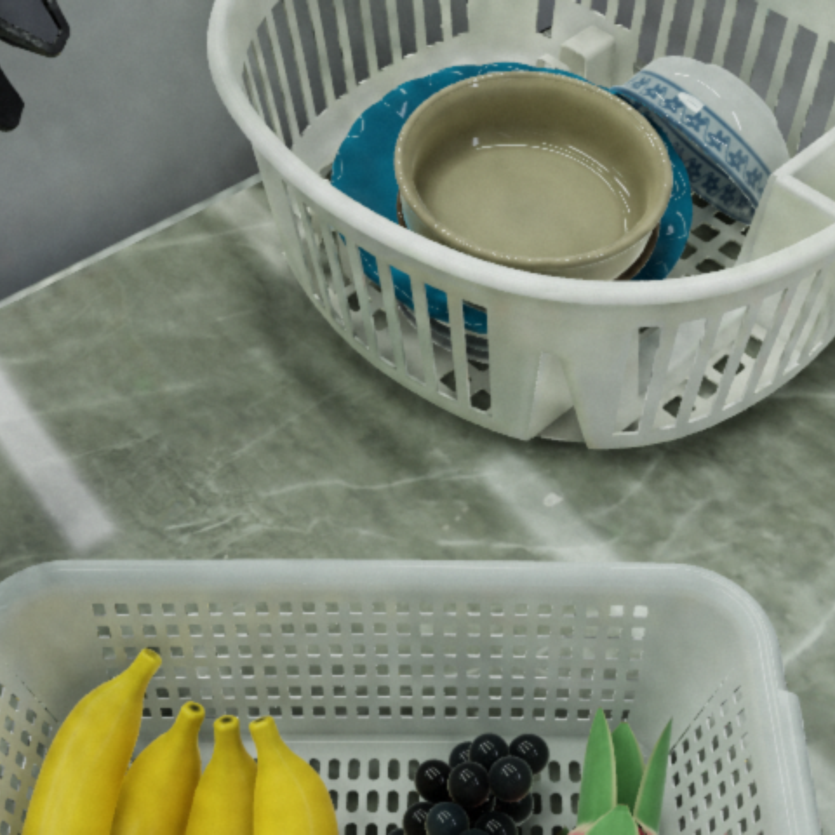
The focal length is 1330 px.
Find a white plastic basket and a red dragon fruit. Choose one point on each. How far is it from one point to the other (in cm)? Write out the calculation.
White plastic basket: pixel (700, 604), depth: about 58.0 cm
Red dragon fruit: pixel (602, 808), depth: about 56.2 cm
Offset in the image plane: about 9.5 cm
Depth offset = 58.0 - 56.2 = 1.8 cm
Distance = sqrt(offset in the image plane^2 + depth offset^2) = sqrt(9.5^2 + 1.8^2) = 9.7 cm
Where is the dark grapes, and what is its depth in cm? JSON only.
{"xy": [491, 790], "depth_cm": 57.2}
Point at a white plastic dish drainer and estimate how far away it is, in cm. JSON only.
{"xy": [595, 394], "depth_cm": 69.2}
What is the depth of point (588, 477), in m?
0.748
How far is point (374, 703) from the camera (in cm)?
63.5
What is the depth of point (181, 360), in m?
0.814
